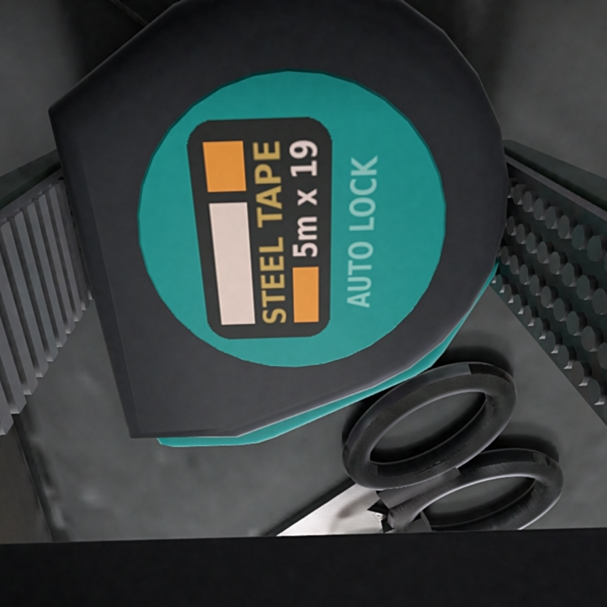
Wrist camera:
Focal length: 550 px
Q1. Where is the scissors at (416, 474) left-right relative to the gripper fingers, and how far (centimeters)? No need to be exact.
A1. 4 to the right

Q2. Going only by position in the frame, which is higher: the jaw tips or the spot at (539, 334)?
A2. the jaw tips

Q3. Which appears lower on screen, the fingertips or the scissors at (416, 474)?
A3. the scissors at (416, 474)

